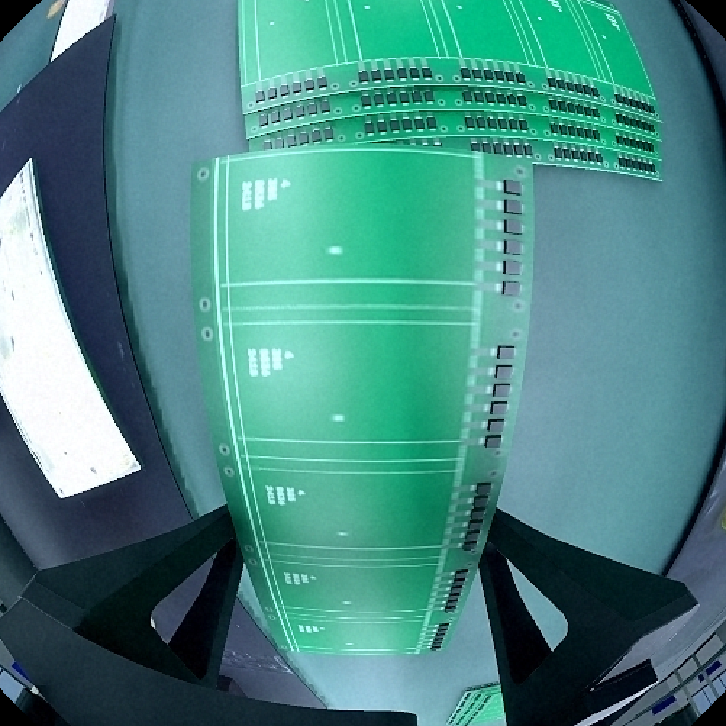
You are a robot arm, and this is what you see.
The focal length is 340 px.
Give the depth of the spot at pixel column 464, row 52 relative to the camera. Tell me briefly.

86 mm, roughly.

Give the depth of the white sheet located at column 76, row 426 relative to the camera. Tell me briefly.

135 mm, roughly.

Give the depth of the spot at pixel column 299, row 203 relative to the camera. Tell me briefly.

66 mm, roughly.

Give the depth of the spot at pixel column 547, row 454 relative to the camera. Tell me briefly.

147 mm, roughly.

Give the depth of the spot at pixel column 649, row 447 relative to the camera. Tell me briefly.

148 mm, roughly.

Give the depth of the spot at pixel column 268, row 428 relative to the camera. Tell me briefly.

81 mm, roughly.

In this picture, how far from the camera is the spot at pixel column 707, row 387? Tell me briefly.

Somewhere near 137 mm.

